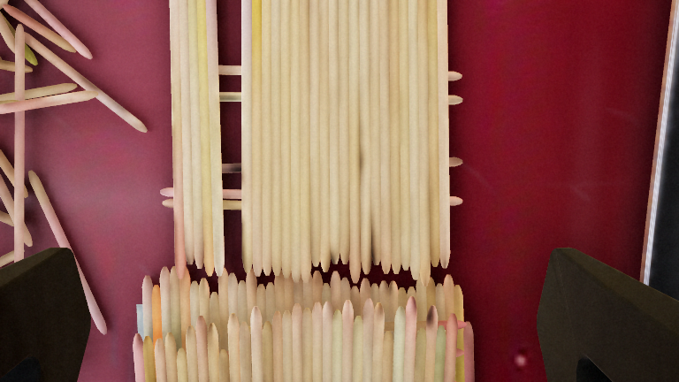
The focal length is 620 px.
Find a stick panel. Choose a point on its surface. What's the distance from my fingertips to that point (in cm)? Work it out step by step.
Where the fingertips would meet: at (313, 284), depth: about 8.7 cm
Stick panel: at (330, 122), depth: about 11.8 cm
Forward = object depth - fingertip depth = 11.8 - 8.7 = 3.1 cm
Right of the fingertips: about 0.2 cm
Down from the fingertips: about -2.6 cm
Distance = sqrt(forward^2 + right^2 + down^2) = sqrt(3.1^2 + 0.2^2 + (-2.6)^2) = 4.1 cm
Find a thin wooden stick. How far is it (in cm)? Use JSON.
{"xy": [135, 123], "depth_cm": 12.0}
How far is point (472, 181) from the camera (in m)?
0.12
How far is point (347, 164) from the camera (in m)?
0.12
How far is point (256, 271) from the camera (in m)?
0.12
